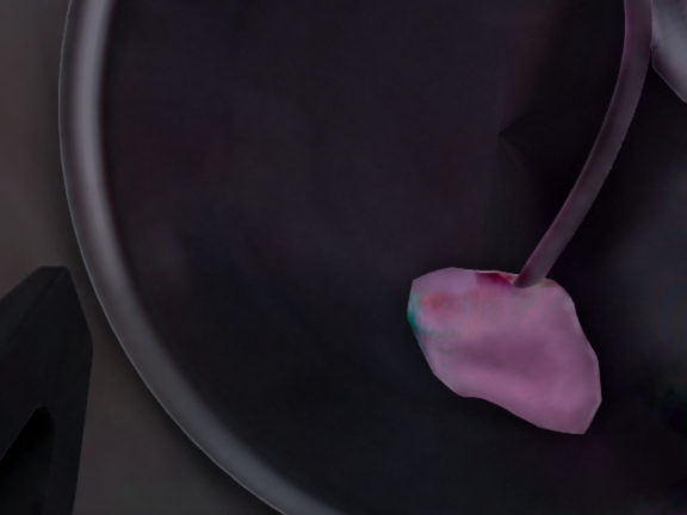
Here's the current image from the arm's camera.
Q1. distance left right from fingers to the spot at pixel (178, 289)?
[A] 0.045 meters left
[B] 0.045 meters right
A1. A

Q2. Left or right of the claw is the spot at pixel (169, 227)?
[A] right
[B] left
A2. B

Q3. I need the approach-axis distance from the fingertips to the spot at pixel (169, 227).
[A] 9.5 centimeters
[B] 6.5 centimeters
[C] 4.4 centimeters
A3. B

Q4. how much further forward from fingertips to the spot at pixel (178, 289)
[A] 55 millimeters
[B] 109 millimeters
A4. A

